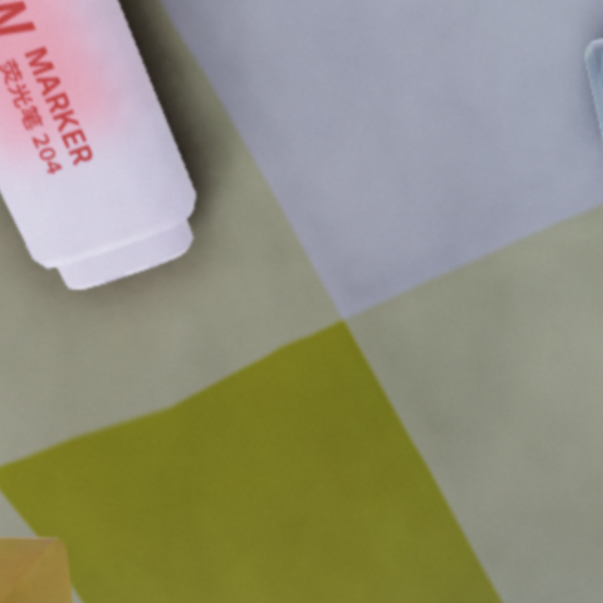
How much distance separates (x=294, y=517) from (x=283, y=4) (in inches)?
2.72

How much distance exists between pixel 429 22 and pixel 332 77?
1.3 cm

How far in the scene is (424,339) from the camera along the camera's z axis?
16.7 centimetres

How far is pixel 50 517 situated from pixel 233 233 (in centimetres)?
5.1

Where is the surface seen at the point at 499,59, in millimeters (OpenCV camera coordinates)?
(23, -28, 152)

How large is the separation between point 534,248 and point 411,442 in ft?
0.10

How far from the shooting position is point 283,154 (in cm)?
16.1

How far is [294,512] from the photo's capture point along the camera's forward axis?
17.9 cm

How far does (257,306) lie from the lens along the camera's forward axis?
0.553 feet

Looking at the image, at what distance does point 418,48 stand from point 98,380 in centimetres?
6.2

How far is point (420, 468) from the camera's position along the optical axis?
6.82 inches

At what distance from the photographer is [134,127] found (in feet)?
0.50

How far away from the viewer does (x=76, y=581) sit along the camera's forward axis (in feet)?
0.62

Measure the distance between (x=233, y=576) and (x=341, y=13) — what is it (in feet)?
0.26

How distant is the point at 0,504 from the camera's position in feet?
0.61

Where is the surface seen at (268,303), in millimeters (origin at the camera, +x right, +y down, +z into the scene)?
(-4, 0, 168)

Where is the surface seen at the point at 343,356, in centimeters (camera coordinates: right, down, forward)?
(0.5, 0.7, 16.9)

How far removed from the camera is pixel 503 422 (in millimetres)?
169
